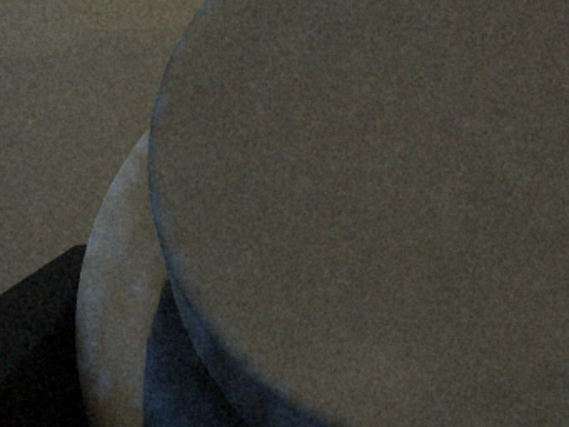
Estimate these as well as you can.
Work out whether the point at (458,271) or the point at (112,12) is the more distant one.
The point at (112,12).

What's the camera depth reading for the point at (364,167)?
~6.5 cm.

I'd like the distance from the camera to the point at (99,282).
~8.7 cm.

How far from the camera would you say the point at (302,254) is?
~6.3 cm.

